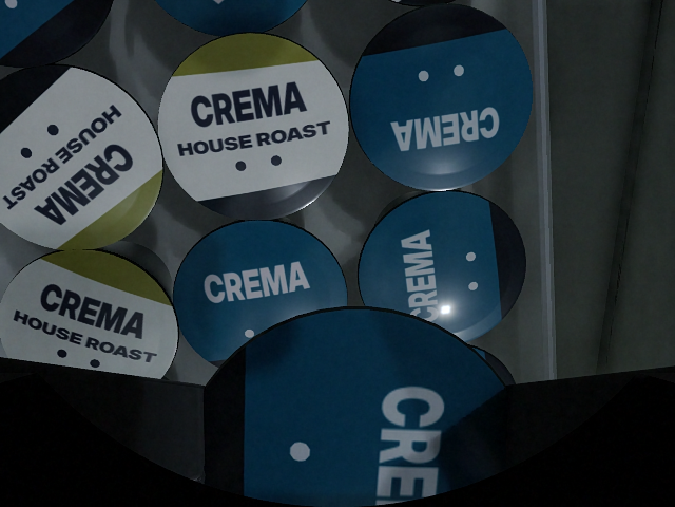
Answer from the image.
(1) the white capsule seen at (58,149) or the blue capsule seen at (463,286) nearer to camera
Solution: That would be the white capsule.
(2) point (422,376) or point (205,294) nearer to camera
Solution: That would be point (422,376).
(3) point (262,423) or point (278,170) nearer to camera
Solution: That would be point (262,423).
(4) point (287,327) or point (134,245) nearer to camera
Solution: That would be point (287,327).
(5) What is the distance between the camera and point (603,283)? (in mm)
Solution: Maybe 204 millimeters.
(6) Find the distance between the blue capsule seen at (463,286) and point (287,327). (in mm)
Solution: approx 97 millimeters
